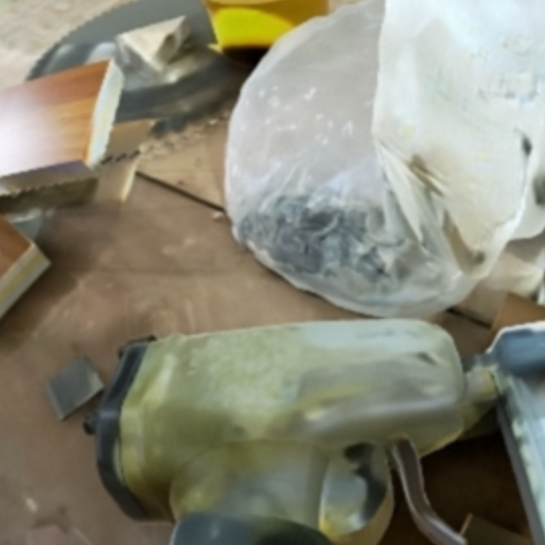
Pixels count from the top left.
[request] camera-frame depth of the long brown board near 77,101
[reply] I'd estimate 26.8 centimetres.
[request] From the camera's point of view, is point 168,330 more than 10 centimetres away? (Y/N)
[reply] Y.
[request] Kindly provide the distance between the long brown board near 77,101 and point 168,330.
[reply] About 12.9 centimetres.
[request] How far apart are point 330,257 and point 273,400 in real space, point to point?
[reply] It's about 9.6 centimetres.
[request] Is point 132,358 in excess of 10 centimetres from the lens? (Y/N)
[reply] Y.
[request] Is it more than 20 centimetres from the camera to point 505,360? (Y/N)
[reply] N.
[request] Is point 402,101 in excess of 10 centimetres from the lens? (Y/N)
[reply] Y.
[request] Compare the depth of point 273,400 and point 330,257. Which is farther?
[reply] Point 330,257 is deeper.
